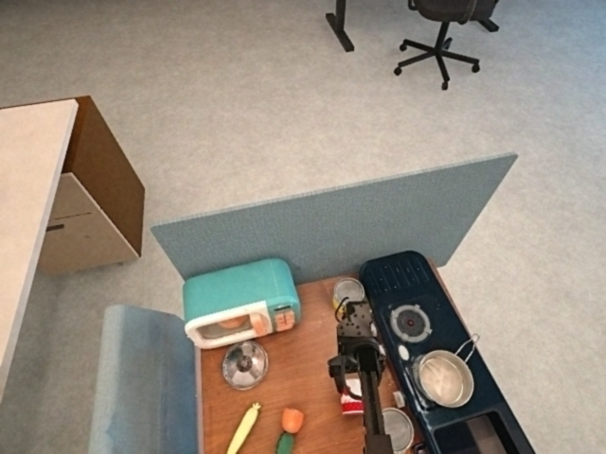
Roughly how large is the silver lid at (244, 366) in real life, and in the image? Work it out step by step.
Real size ≈ 9.8 cm
Opposite edges: (244, 340), (244, 389)
Size in pixels = 389 - 340 = 49 px
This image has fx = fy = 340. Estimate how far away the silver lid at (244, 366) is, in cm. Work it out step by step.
Distance = focal length * real size / size in pixels = 340 * 9.8 / 49 = 68.0 cm
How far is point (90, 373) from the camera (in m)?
1.371
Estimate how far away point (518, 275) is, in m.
1.588
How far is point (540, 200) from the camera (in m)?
1.849
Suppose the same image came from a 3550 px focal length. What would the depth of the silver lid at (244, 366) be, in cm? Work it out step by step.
Distance = focal length * real size / size in pixels = 3550 * 9.8 / 49 = 710.0 cm
